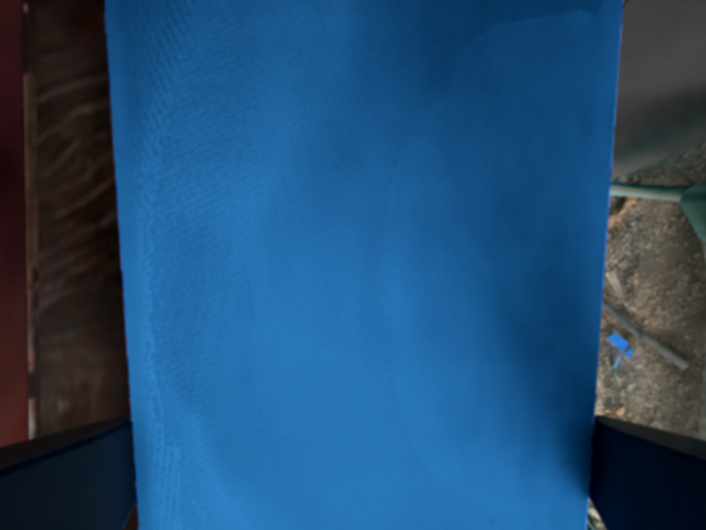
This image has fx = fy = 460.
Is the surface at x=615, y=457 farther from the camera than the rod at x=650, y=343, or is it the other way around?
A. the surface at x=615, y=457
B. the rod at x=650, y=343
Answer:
B
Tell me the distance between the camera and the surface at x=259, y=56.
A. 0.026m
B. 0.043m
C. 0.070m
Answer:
C
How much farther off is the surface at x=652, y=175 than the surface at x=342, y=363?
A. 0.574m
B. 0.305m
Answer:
A
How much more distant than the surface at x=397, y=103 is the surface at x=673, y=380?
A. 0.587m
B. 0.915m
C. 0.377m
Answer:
A
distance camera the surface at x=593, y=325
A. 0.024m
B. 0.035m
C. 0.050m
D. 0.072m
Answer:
D
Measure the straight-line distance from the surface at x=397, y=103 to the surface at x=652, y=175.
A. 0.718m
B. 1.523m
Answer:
A
